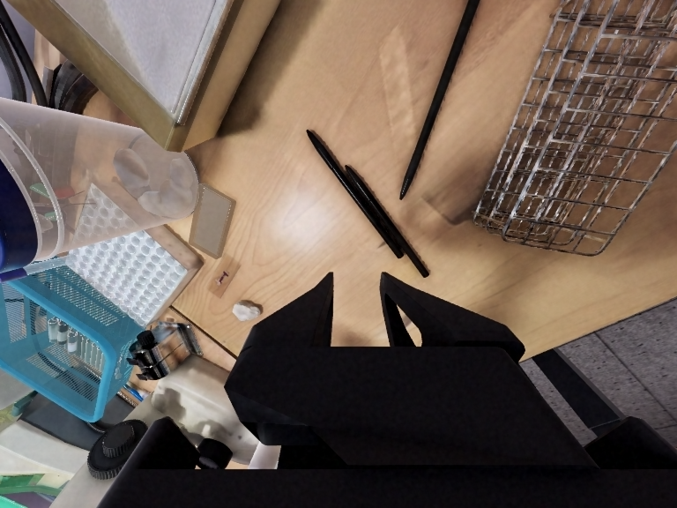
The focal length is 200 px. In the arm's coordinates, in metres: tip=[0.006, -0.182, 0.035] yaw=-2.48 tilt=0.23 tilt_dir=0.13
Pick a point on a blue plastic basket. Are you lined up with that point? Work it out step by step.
Blue plastic basket: at (69, 311)
Spot straight below the gripper: (366, 237)
Gap right in the image ≈ -0.394 m
Gap up in the image ≈ -0.111 m
Image right, in the arm's axes = (cos(yaw), sin(yaw)) = (cos(-2.48), sin(-2.48)) = (-0.789, -0.614)
Image up, in the arm's axes = (-sin(yaw), cos(yaw)) = (0.614, -0.789)
Move = gap right * image right + gap up * image up = -0.394 * (-0.789, -0.614) + (-0.111) * (0.614, -0.789) = (0.243, 0.329) m
Target = tip + move = (0.006, -0.182) + (0.243, 0.329) = (0.249, 0.147) m
Length of the move = sqrt(0.243^2 + 0.329^2) = 0.409 m
Lined up (within 0.02 m)? 0.409 >= 0.02, so no
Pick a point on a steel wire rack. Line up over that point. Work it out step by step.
Steel wire rack: at (592, 49)
Spot straight below the gripper: (366, 237)
Gap right in the image ≈ 0.111 m
Gap up in the image ≈ 0.125 m
Image right, in the arm's axes = (cos(yaw), sin(yaw)) = (cos(-2.48), sin(-2.48)) = (-0.789, -0.614)
Image up, in the arm's axes = (-sin(yaw), cos(yaw)) = (0.614, -0.789)
Move = gap right * image right + gap up * image up = 0.111 * (-0.789, -0.614) + 0.125 * (0.614, -0.789) = (-0.011, -0.167) m
Target = tip + move = (0.006, -0.182) + (-0.011, -0.167) = (-0.005, -0.349) m
Length of the move = sqrt((-0.011)^2 + (-0.167)^2) = 0.167 m
Lined up before the move (within 0.02 m)? 0.167 >= 0.02, so no
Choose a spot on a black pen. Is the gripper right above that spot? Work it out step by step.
Black pen: at (354, 178)
Spot straight below the gripper: (366, 237)
Gap right in the image ≈ -0.013 m
Gap up in the image ≈ 0.061 m
Image right, in the arm's axes = (cos(yaw), sin(yaw)) = (cos(-2.48), sin(-2.48)) = (-0.789, -0.614)
Image up, in the arm's axes = (-sin(yaw), cos(yaw)) = (0.614, -0.789)
Move = gap right * image right + gap up * image up = -0.013 * (-0.789, -0.614) + 0.061 * (0.614, -0.789) = (0.048, -0.040) m
Target = tip + move = (0.006, -0.182) + (0.048, -0.040) = (0.054, -0.222) m
Length of the move = sqrt(0.048^2 + (-0.040)^2) = 0.062 m
Lined up (within 0.02 m)? 0.062 >= 0.02, so no
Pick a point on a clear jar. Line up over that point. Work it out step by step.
Clear jar: at (95, 190)
Spot straight below the gripper: (366, 237)
Gap right in the image ≈ -0.188 m
Gap up in the image ≈ 0.054 m
Image right, in the arm's axes = (cos(yaw), sin(yaw)) = (cos(-2.48), sin(-2.48)) = (-0.789, -0.614)
Image up, in the arm's axes = (-sin(yaw), cos(yaw)) = (0.614, -0.789)
Move = gap right * image right + gap up * image up = -0.188 * (-0.789, -0.614) + 0.054 * (0.614, -0.789) = (0.181, 0.073) m
Target = tip + move = (0.006, -0.182) + (0.181, 0.073) = (0.187, -0.109) m
Length of the move = sqrt(0.181^2 + 0.073^2) = 0.195 m
Lined up before the move (within 0.02 m)? 0.195 >= 0.02, so no
